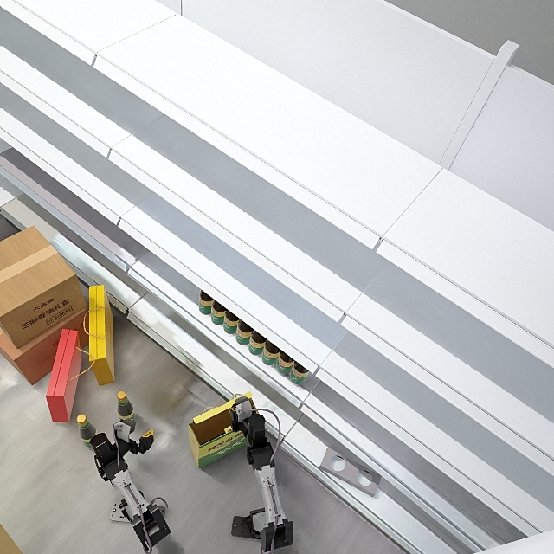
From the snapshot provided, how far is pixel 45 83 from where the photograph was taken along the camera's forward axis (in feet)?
5.671

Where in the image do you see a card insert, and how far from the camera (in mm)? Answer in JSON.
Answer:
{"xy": [344, 476], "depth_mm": 2000}

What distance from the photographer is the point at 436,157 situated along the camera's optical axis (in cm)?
126.9

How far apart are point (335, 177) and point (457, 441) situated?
2.960 ft

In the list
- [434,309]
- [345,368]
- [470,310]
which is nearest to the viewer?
[470,310]

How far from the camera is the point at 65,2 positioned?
145.3cm

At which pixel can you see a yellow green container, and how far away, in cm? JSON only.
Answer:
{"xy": [215, 452], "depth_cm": 200.0}

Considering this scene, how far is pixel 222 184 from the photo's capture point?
1576 millimetres

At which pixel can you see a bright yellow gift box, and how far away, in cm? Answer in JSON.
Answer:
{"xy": [97, 320], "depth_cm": 212.6}

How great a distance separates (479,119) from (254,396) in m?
1.448

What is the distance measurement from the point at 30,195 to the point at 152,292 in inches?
29.61

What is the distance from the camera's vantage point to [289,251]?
1.463 m

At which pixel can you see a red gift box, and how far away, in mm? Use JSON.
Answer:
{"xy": [68, 350], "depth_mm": 2023}

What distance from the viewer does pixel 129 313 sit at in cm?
232.2

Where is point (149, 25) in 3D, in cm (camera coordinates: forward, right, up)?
(144.6, -35.8, 70.6)

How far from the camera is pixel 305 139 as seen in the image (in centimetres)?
125.9

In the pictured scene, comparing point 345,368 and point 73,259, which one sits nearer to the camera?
point 345,368

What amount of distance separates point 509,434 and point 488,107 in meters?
0.770

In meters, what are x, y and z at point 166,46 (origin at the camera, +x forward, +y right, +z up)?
(1.401, -0.300, 0.627)

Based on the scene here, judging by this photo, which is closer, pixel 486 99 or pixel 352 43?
pixel 486 99

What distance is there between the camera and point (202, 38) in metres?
1.446
